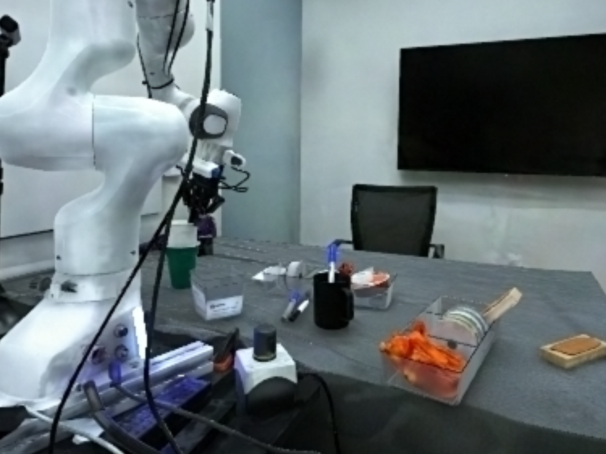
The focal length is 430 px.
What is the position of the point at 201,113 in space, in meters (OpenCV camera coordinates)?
(-0.126, -0.142, 0.533)

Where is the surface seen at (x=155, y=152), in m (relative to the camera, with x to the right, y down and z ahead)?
(-0.208, -0.107, 0.614)

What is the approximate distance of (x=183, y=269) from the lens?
1.176 m

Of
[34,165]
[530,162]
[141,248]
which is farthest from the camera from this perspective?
[530,162]

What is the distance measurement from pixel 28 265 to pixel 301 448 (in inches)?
40.16

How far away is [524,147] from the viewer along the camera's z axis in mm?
2308

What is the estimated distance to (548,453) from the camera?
2.012 feet

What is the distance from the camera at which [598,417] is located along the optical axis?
0.629 meters

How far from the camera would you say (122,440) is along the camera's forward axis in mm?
508

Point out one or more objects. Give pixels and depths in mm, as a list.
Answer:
- stop button box (257, 370): 634 mm

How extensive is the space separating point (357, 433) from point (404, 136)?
6.921ft

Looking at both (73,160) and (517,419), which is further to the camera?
(517,419)

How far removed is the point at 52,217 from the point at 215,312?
74.5cm

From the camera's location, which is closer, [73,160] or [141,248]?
[73,160]

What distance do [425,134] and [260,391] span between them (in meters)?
2.177

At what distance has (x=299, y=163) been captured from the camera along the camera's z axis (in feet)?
9.991

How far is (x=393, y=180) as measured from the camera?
2776 mm

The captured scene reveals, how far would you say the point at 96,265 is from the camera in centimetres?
60.7
